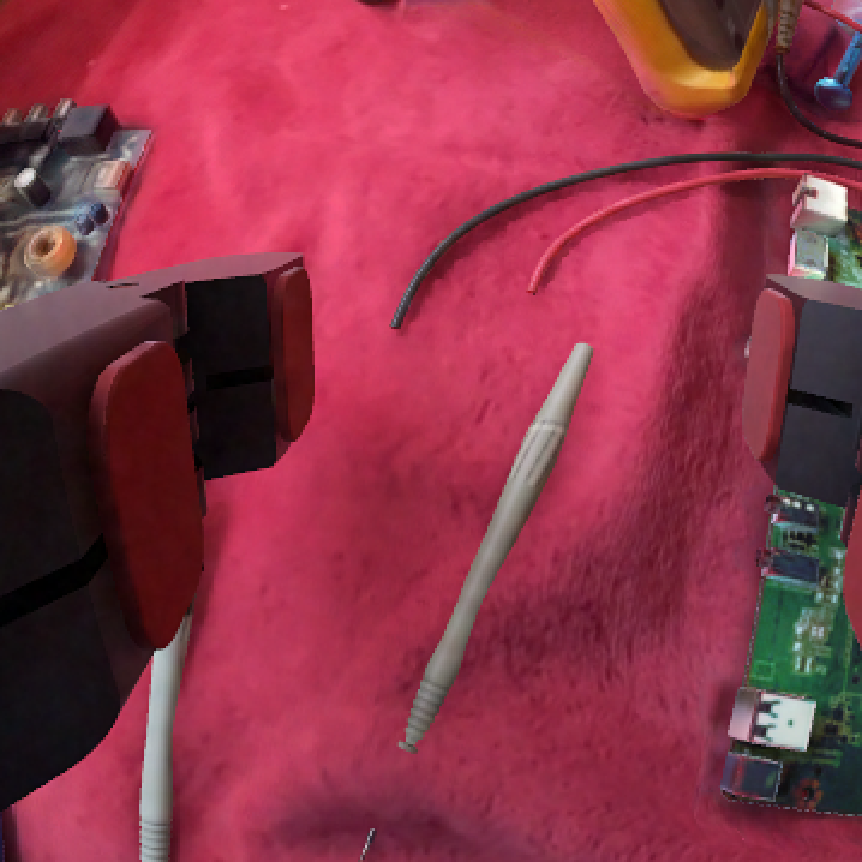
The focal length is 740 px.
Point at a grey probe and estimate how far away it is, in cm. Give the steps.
Pixel: (519, 491)
Edge pixels: (410, 752), (585, 343)
Size in the image = sqrt((585 - 410)^2 + (752 - 343)^2) = 445 px
Actual size ≈ 11.8 cm
Distance from the camera = focal length * actual size / size in the image = 740 * 11.8 / 445 = 19.6 cm
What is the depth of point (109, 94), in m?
0.222
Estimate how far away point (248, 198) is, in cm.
21.0
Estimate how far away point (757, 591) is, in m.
0.199
